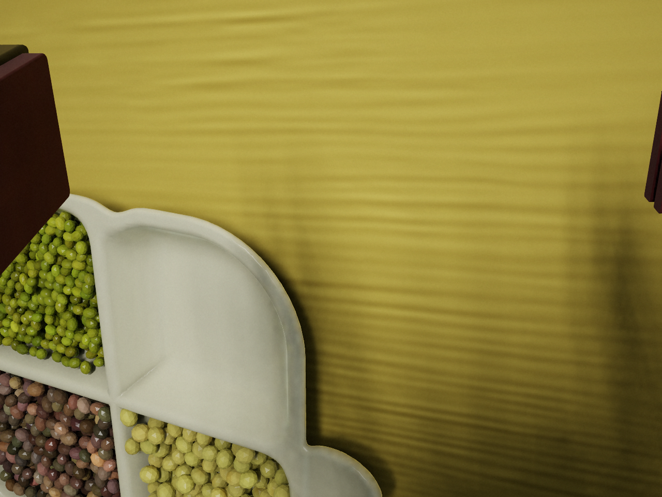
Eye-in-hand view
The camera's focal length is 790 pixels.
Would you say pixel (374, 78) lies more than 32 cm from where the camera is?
no
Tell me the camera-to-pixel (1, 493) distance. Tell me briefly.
Maybe 34.2 cm.
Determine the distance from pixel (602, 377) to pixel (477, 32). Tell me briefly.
About 10.1 cm.
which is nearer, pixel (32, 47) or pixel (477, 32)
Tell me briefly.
It's pixel (477, 32).
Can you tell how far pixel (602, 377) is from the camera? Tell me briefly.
It's roughly 22.1 cm from the lens.
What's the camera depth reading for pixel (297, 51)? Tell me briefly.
Looks like 22.7 cm.
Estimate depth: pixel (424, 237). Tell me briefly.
I'd estimate 23.0 cm.
